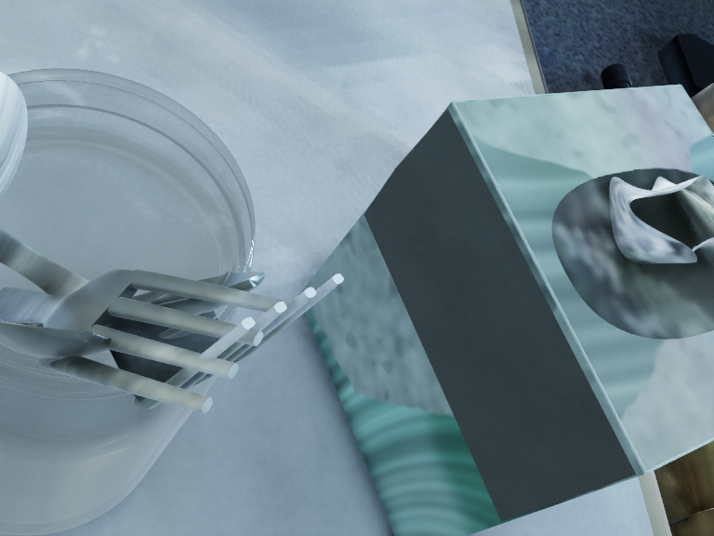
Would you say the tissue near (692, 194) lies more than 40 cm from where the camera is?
no

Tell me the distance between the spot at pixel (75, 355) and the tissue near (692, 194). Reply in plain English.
That's roughly 18.3 cm.

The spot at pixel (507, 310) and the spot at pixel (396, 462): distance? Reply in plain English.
It comes to 9.2 cm.

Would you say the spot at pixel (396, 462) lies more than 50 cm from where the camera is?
no

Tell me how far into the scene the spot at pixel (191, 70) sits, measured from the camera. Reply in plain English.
It's about 35.2 cm away.

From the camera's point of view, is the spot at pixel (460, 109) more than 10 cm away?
yes

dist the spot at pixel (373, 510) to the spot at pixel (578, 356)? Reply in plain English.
Straight line: 12.8 cm.

